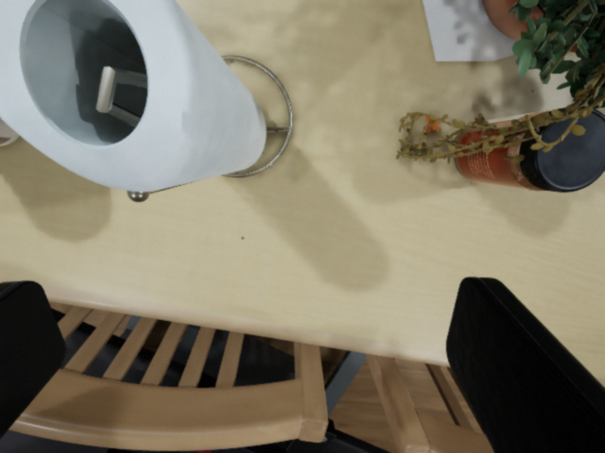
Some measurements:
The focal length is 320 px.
Input: how far away is the potted green plant at [537, 41] from the camera in this shot
Answer in millimeters. Number only.
Output: 168
Input: Does the paper towel holder at [104, 93] or the spot at pixel [264, 438] sit farther from the camera?
Output: spot at pixel [264, 438]
Input: If you measured from the camera, would the spot at pixel [451, 337] or the spot at pixel [513, 211] be closer?
Output: spot at pixel [451, 337]
Input: Estimate how far from the lens the spot at pixel [11, 262] is. Answer in millimeters. Number only.
Output: 393
Input: Distance from camera: which is greater, the spot at pixel [159, 24] or the spot at pixel [292, 255]?
Output: spot at pixel [292, 255]
Input: How far does the spot at pixel [21, 236] lie from the point of view of this shot, in millimeters? Number only.
Output: 387
Input: need distance the potted green plant at [537, 41] to the spot at pixel [513, 211]
Answer in millimeters. Number only.
Output: 310
